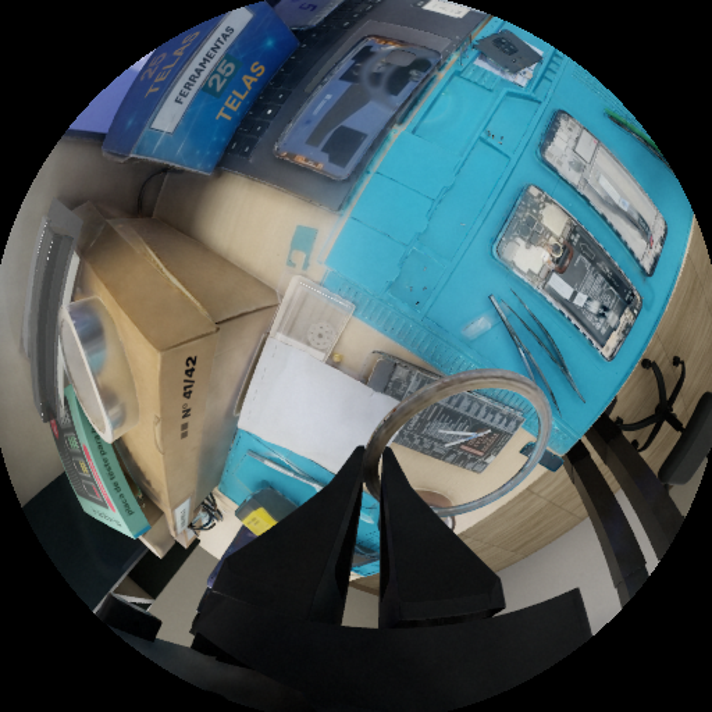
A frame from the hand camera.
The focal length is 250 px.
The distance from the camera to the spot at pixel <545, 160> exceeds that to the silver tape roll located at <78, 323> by 3.9 centimetres.
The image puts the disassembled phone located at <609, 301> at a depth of 13.2 centimetres.
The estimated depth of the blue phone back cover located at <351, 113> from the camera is 13.1 centimetres.
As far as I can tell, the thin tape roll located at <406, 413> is 8.6 centimetres from the camera.
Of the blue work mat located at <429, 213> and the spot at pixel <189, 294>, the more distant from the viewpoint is the blue work mat located at <429, 213>.
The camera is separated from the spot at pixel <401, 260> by 17.2 centimetres.
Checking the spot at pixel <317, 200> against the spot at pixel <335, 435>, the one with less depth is the spot at pixel <317, 200>.
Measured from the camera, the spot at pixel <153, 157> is 10.5 centimetres away.
